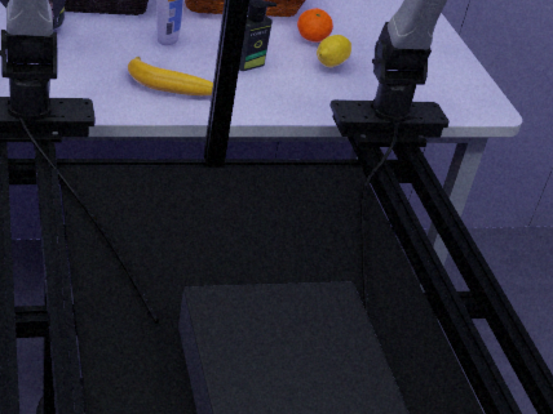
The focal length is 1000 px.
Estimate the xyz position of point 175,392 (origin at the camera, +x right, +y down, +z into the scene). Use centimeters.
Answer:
(-12.4, 22.7, 120.5)

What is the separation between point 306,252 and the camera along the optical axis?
147.1 centimetres

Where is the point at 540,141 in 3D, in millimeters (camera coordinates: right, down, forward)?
(723, -179, 2762)

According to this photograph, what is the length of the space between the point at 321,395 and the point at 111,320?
311mm

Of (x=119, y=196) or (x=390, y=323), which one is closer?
(x=390, y=323)

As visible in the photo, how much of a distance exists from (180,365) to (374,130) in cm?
63.1

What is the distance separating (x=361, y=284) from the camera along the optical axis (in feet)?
4.69

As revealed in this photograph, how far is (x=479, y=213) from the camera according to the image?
2.88m

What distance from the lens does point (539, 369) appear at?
4.322ft

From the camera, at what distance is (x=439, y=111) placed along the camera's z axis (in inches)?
68.91

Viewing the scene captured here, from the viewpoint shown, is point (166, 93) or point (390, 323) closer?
point (390, 323)

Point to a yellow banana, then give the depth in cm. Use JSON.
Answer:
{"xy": [166, 84], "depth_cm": 177.8}

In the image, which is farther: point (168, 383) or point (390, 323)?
point (390, 323)

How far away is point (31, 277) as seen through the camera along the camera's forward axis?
2.43 m

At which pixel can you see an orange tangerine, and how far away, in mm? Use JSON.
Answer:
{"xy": [318, 27], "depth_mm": 2010}

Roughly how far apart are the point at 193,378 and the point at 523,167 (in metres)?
1.81

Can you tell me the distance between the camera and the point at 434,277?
143.1cm

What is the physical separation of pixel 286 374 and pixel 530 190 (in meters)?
1.86

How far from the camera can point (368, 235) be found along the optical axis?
1529 mm
